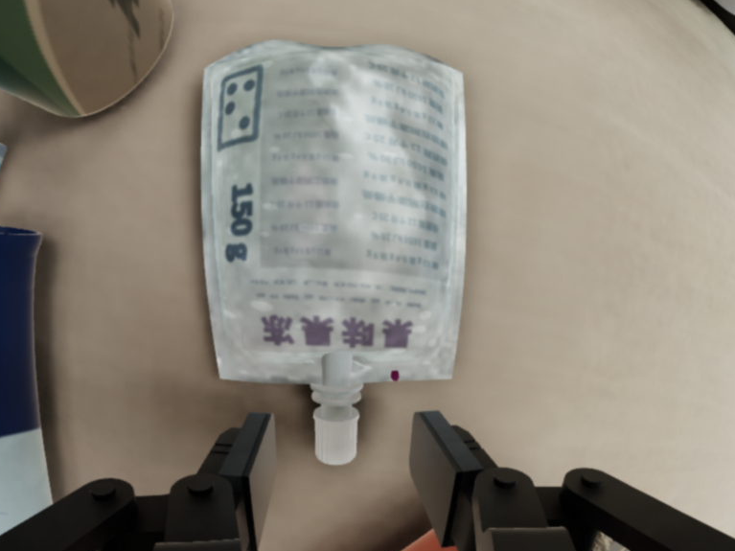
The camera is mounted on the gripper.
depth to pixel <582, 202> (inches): 5
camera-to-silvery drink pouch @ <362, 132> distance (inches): 4
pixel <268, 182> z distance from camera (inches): 4
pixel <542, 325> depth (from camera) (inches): 5
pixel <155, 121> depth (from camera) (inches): 4
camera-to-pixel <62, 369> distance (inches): 4
